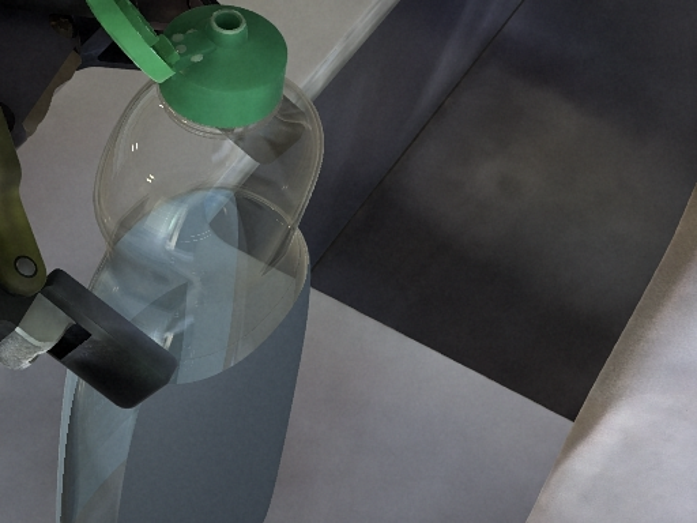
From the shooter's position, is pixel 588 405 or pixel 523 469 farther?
pixel 523 469

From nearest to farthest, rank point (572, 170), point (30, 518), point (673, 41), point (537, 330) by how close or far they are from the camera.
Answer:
1. point (30, 518)
2. point (537, 330)
3. point (572, 170)
4. point (673, 41)

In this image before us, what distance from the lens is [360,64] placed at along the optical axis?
2.711ft

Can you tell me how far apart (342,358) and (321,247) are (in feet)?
0.784

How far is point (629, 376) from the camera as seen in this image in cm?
45.2

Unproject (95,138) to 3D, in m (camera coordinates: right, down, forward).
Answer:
(-0.094, -0.046, 0.726)

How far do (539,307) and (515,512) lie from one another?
28.9 cm

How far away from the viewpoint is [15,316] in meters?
0.444

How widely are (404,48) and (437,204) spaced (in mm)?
100

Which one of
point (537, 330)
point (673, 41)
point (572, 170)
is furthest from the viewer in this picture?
point (673, 41)

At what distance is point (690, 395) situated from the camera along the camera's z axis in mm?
449

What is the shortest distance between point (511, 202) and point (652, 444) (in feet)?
1.727

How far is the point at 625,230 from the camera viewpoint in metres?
0.963

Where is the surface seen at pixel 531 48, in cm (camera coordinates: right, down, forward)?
(9.7, -11.3, 103.4)

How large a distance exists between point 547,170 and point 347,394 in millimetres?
343

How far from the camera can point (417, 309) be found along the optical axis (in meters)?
0.907

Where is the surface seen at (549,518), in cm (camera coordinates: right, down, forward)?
(4.4, 5.6, 42.4)

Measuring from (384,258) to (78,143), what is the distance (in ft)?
0.773

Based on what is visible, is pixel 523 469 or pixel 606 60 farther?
pixel 606 60

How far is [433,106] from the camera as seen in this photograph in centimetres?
98.3

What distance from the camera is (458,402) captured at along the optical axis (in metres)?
0.668

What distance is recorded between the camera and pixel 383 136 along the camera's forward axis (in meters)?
0.918

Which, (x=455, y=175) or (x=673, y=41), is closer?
(x=455, y=175)
